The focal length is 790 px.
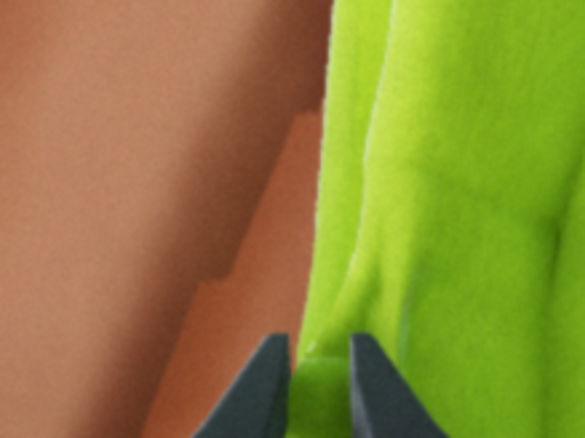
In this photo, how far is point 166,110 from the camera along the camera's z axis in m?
0.21

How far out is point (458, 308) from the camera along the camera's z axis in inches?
4.95

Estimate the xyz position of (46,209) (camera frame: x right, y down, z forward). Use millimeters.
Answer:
(-62, -1, 213)

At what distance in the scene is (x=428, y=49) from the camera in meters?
0.12

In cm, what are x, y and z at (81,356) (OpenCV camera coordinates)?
(-5.0, 3.4, 19.4)

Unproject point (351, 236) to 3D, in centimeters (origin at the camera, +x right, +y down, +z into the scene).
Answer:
(1.3, 0.4, 16.7)

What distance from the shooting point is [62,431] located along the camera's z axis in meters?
0.19

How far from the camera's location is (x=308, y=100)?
208 mm

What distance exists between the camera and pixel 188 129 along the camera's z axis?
0.21m

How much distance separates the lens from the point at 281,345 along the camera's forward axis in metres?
0.11

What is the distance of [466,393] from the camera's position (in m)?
0.12

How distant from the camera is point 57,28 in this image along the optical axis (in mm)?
229
